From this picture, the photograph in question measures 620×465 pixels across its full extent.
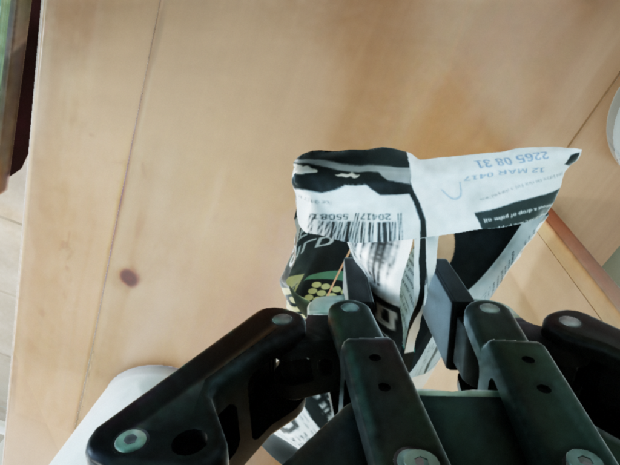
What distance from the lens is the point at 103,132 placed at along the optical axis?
1.267 ft

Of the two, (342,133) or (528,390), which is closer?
(528,390)

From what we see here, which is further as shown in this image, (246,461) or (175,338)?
(175,338)

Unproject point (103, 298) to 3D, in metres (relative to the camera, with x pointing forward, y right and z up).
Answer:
(0.471, -0.202, -0.064)

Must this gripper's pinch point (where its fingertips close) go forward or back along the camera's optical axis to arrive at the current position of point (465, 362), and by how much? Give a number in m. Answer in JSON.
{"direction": "back", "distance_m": 0.042}

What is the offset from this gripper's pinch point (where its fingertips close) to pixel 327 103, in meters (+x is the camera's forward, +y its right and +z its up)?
(0.184, -0.017, 0.113)

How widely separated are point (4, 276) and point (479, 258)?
5.968ft

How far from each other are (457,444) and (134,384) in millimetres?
464

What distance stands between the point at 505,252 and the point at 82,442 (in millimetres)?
404

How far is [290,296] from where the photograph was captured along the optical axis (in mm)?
202

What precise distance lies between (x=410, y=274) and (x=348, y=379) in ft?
0.328

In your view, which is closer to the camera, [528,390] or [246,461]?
[528,390]

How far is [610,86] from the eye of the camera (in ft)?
1.084

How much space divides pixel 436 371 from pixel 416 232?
1.002ft

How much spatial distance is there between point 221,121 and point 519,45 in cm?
21.8

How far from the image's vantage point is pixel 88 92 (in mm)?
371

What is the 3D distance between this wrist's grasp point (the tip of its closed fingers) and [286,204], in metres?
0.237

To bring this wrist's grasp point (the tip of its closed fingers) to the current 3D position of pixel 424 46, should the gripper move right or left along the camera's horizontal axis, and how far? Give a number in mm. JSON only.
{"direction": "right", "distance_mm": 49}

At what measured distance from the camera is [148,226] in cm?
42.5

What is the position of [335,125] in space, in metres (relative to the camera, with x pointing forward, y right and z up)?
(0.363, 0.019, 0.081)

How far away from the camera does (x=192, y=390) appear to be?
0.093 meters

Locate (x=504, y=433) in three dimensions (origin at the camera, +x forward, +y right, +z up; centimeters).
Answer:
(8.6, 3.5, -3.6)

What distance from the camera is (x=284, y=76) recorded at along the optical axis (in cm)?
35.0

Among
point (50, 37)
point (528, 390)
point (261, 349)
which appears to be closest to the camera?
point (528, 390)

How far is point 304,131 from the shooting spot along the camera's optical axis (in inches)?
14.51

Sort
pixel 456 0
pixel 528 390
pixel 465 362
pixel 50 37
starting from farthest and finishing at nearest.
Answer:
pixel 50 37
pixel 456 0
pixel 465 362
pixel 528 390

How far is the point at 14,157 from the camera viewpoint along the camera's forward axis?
60.9 centimetres
